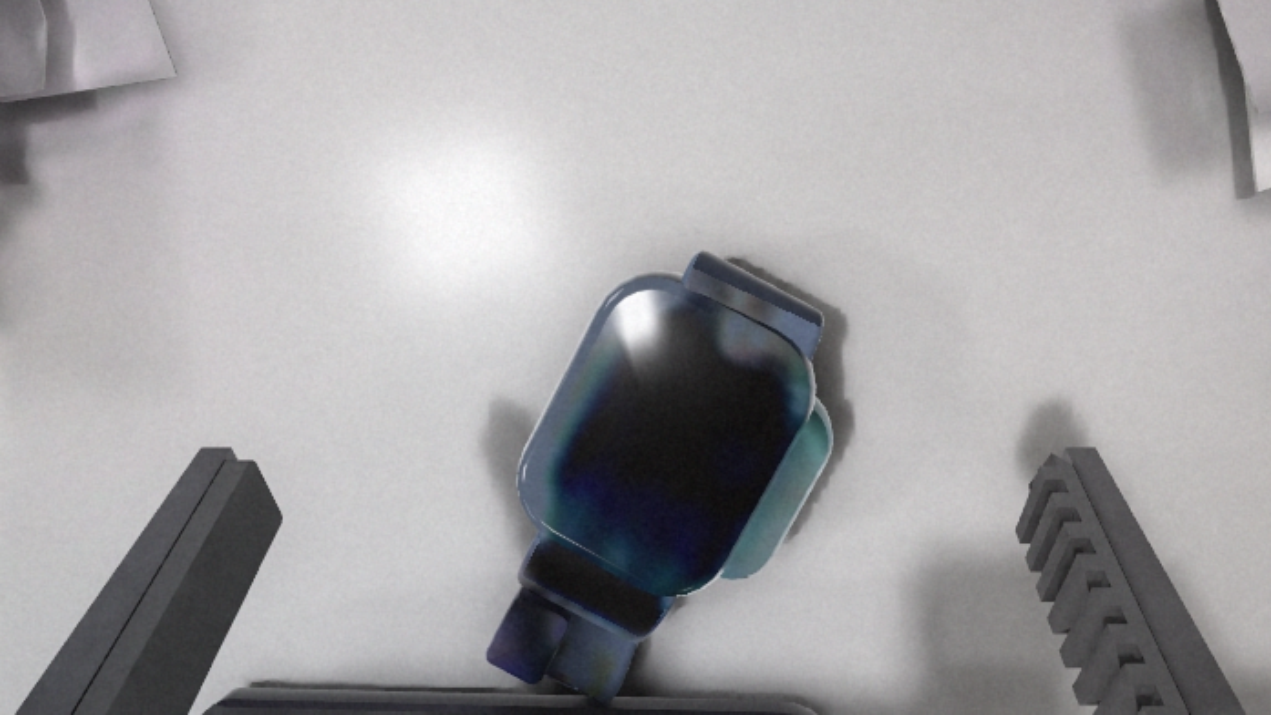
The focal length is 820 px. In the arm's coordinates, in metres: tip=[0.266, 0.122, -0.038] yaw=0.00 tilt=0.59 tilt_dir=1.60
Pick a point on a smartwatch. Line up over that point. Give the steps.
Smartwatch: pixel (728, 438)
Going straight down, the gripper lands at: (664, 436)
Offset right in the image ~ 0.010 m
Offset up in the image ~ 0.000 m
Image right, in the arm's axes = (cos(yaw), sin(yaw)) = (cos(0.00), sin(0.00)) = (1.000, 0.000)
Image up, in the arm's axes = (-sin(yaw), cos(yaw)) = (0.000, 1.000)
Move = offset right * image right + offset up * image up = 0.010 * (1.000, 0.000) + 0.000 * (0.000, 1.000) = (0.010, 0.000) m
New position = tip + move = (0.266, 0.122) + (0.010, 0.000) = (0.276, 0.122) m
Length of the move = sqrt(0.010**2 + 0.000**2) = 0.010 m
Lined up to begin with (within 0.02 m)? 0.010 < 0.02, so yes
